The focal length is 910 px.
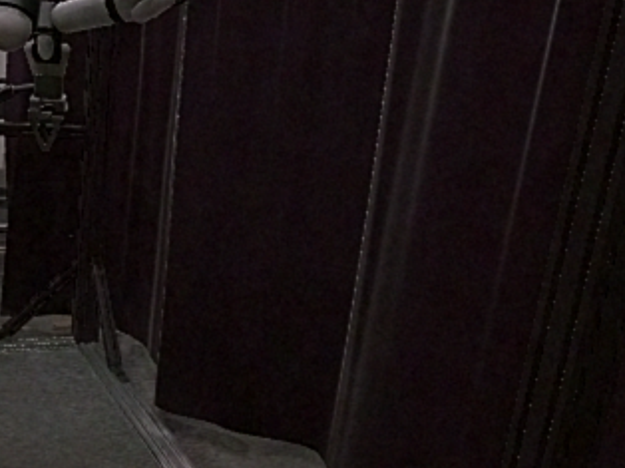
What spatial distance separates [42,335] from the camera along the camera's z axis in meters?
3.089

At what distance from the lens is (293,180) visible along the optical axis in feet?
7.555

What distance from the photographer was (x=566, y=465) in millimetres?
1175

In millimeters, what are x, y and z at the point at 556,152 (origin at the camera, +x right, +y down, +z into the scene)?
(414, -138, 1637)

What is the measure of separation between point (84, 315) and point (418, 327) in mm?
1458

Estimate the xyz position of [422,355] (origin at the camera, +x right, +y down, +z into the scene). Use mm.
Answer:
(226, 256, 1927)

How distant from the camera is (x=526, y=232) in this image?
169.2cm

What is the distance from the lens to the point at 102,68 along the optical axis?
9.174 ft

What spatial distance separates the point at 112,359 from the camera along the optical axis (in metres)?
2.827

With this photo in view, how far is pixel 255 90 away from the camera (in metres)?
2.303

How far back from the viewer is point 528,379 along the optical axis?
1.194 m

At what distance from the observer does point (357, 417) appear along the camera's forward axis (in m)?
2.173

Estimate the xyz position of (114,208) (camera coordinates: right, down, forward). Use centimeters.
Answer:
(-67.0, -8.6, 302.3)

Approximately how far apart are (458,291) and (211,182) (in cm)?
78.4
